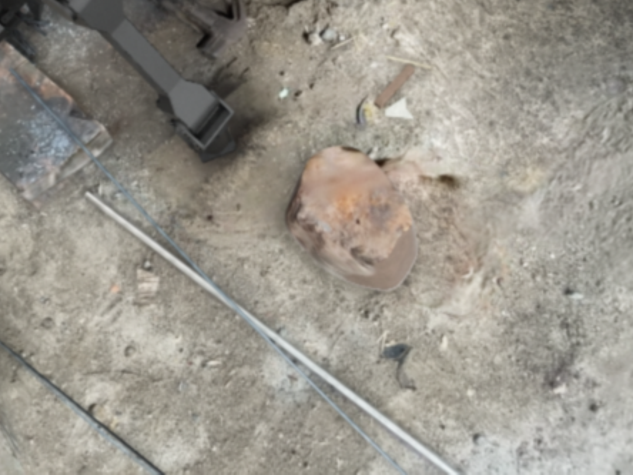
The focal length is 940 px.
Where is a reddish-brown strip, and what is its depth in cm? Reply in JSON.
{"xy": [405, 76], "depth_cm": 172.1}
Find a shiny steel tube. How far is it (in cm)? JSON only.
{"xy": [350, 395], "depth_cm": 153.3}
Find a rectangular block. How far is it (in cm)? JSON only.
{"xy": [0, 119], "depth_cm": 158.1}
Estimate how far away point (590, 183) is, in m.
1.690
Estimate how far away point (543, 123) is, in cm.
171.8
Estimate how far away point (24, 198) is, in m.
1.607
